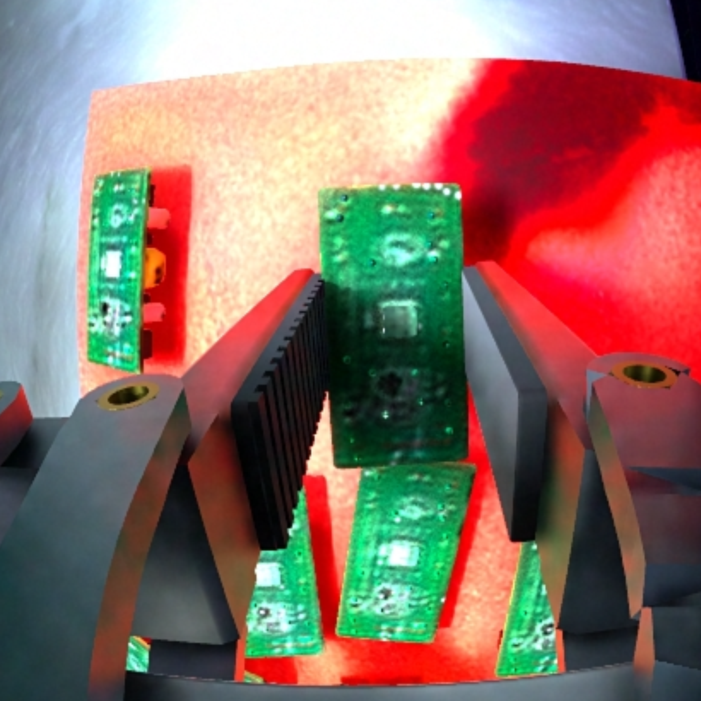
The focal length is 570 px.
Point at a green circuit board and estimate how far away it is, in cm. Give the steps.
Pixel: (388, 377)
Opposite edges: (388, 184), (400, 464)
Span in pixels = √((400 - 388)² + (464 - 184)²) = 280 px
Real span ≈ 5.7 cm
Distance from the camera = focal length · real span / span in pixels = 570 · 5.7 / 280 = 11.6 cm
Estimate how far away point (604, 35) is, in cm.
12.5
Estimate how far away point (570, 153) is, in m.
0.131
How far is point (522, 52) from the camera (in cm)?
13.0
